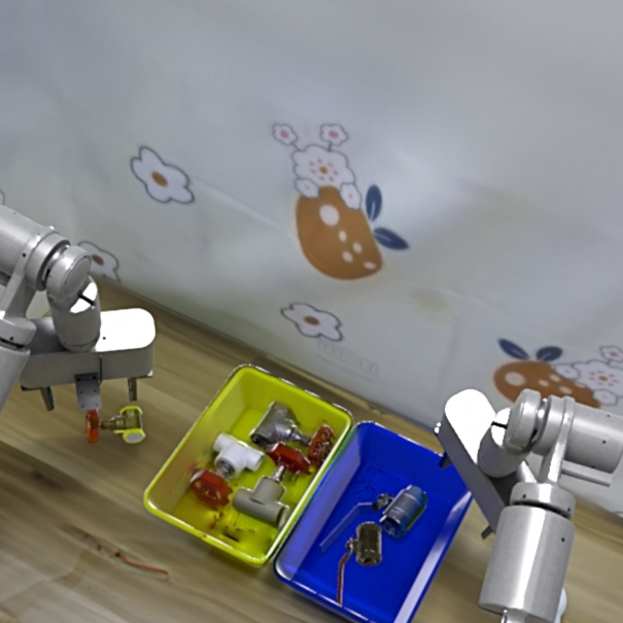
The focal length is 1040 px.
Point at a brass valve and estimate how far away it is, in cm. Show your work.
Location: (92, 423)
Endpoints: (85, 425), (140, 424)
Apparent span = sqrt((140 - 85)^2 + (425 - 424)^2) = 55 px
Actual span: about 7.3 cm
Depth = focal length * actual span / apparent span = 1040 * 7.3 / 55 = 138.0 cm
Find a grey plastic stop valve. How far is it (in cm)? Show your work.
Location: (264, 497)
Endpoints: (255, 519), (287, 445)
Apparent span = sqrt((287 - 255)^2 + (519 - 445)^2) = 81 px
Actual span: about 10.6 cm
Depth = focal length * actual span / apparent span = 1040 * 10.6 / 81 = 136.1 cm
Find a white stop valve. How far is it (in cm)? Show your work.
Location: (214, 493)
Endpoints: (206, 503), (243, 443)
Apparent span = sqrt((243 - 206)^2 + (503 - 443)^2) = 70 px
Actual span: about 9.4 cm
Depth = focal length * actual span / apparent span = 1040 * 9.4 / 70 = 139.7 cm
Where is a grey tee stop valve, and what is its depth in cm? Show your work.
Location: (269, 435)
Endpoints: (261, 420), (327, 454)
Apparent span = sqrt((327 - 261)^2 + (454 - 420)^2) = 74 px
Actual span: about 10.2 cm
Depth = focal length * actual span / apparent span = 1040 * 10.2 / 74 = 143.4 cm
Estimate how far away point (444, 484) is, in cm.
140.9
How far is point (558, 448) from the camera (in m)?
0.98
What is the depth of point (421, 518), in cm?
141.5
